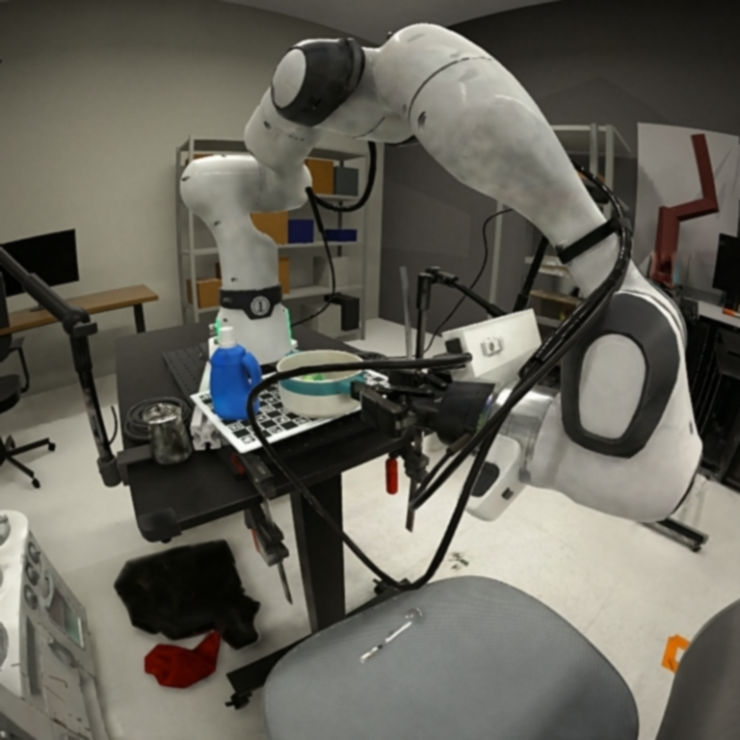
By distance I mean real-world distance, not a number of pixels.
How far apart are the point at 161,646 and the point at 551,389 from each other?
1.208 m

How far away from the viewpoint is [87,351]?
376 millimetres

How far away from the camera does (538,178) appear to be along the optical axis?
270mm

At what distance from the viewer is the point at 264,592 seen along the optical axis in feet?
3.478

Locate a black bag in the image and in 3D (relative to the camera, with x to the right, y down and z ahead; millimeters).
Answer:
(201,597), at (-518, 702, 926)

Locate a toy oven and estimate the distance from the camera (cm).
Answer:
(72, 628), 61.9 cm

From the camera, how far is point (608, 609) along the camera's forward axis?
36.43 inches

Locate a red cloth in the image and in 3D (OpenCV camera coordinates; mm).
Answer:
[179, 673], at (-524, 834, 697)

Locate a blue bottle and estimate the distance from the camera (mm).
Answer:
(232, 393), 470 mm

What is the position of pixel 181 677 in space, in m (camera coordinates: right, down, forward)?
(-0.515, 0.841, 0.686)

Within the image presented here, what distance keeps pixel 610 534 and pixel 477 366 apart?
1549 mm

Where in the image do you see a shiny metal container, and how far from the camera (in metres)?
(166, 443), 0.456 metres

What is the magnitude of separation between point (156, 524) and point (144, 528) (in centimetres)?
1.6

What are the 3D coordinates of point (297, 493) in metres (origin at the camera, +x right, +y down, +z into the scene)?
(-0.122, 0.207, 0.597)

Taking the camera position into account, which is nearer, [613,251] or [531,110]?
[531,110]

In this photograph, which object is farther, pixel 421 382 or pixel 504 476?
pixel 421 382

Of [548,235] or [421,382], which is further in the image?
[421,382]

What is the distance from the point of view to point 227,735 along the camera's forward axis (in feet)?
1.892

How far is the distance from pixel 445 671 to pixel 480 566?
891 millimetres

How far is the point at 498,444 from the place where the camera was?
11.23 inches

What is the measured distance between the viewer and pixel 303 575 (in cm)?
70.9

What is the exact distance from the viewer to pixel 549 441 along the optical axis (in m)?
0.261
